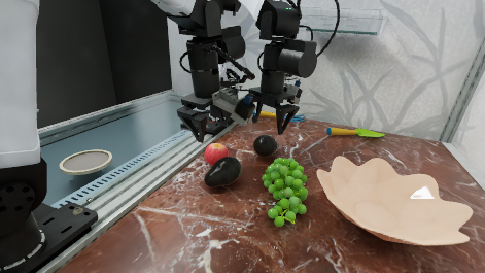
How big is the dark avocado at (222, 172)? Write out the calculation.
Physical size: about 9.0 cm
Edge pixels: (205, 185), (239, 161)
Apparent size = sqrt((239 - 205)^2 + (185 - 161)^2) = 42 px
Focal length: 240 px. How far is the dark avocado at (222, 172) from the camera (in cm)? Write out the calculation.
Distance from the camera = focal length * physical size / apparent size = 240 * 9.0 / 42 = 51.4 cm
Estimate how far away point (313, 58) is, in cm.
48.6
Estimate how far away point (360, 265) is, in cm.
36.7
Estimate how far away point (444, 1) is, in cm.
75.5
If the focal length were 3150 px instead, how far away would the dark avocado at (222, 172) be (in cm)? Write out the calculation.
Distance from the camera = focal length * physical size / apparent size = 3150 * 9.0 / 42 = 675.0 cm
